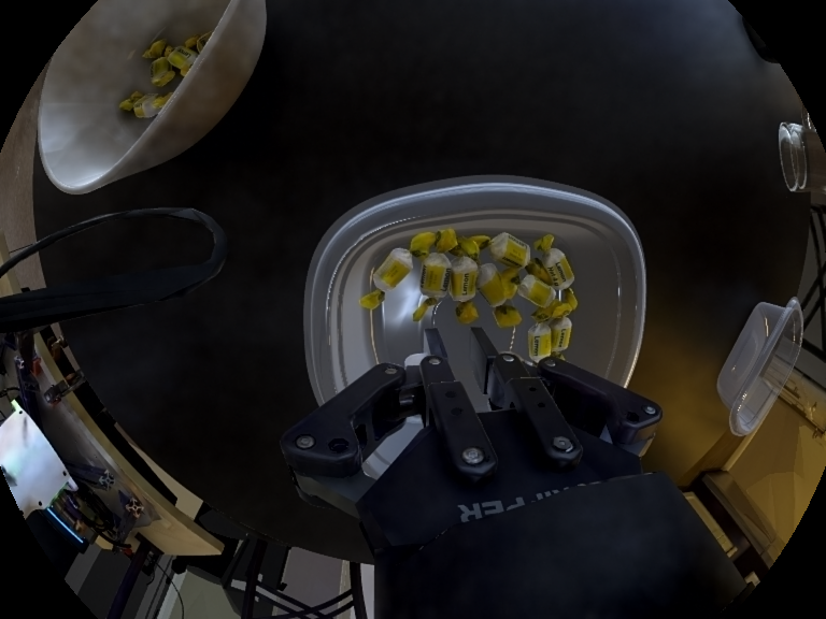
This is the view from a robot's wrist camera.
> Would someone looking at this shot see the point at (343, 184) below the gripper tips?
no
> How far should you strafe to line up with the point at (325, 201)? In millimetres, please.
left 70 millimetres
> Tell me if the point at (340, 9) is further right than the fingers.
no
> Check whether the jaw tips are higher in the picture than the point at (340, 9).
no
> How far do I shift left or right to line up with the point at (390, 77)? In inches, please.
left 1.3 inches
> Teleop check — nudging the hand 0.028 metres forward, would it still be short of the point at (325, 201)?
no
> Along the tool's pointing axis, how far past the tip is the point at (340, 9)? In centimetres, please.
1.6 centimetres
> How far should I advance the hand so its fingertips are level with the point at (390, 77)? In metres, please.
0.016 metres
